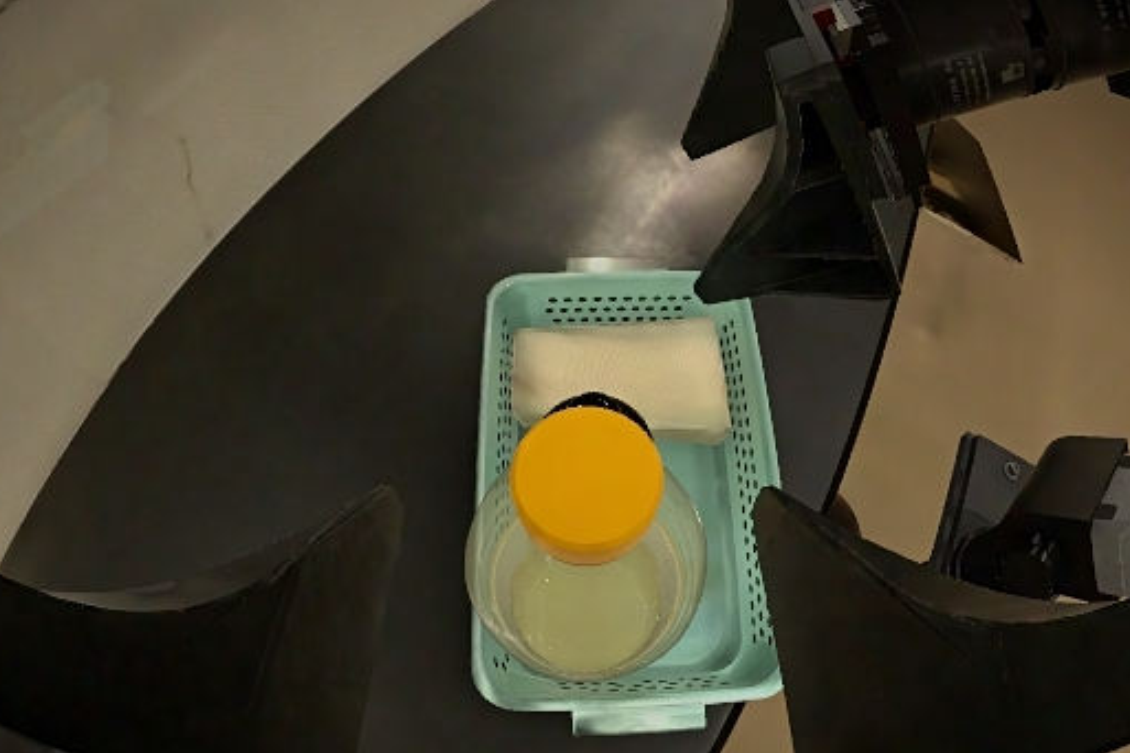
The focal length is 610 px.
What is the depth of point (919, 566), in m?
0.084
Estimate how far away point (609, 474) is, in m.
0.127
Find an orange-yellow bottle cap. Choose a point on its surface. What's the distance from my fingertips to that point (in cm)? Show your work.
Where the fingertips would meet: at (574, 482), depth ~ 13.9 cm
Orange-yellow bottle cap: at (567, 496), depth ~ 12.5 cm
Forward = object depth - fingertip depth = 12.5 - 13.9 = -1.4 cm
Right of the fingertips ~ -0.2 cm
Down from the fingertips ~ 0.2 cm
Distance = sqrt(forward**2 + right**2 + down**2) = sqrt((-1.4)**2 + (-0.2)**2 + 0.2**2) = 1.4 cm
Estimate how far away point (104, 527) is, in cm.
40.1
